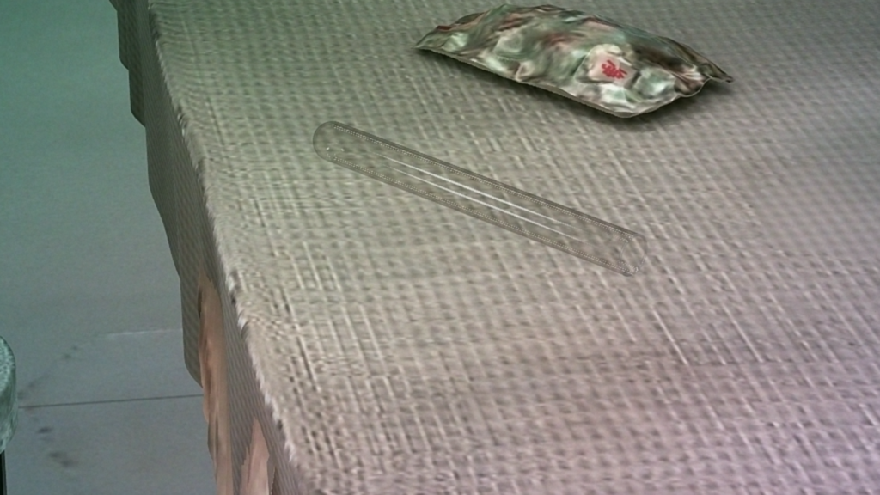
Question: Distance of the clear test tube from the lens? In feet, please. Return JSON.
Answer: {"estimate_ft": 4.1}

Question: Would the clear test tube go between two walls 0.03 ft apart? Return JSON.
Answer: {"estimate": false}

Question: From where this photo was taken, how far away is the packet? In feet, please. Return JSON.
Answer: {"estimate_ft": 4.6}

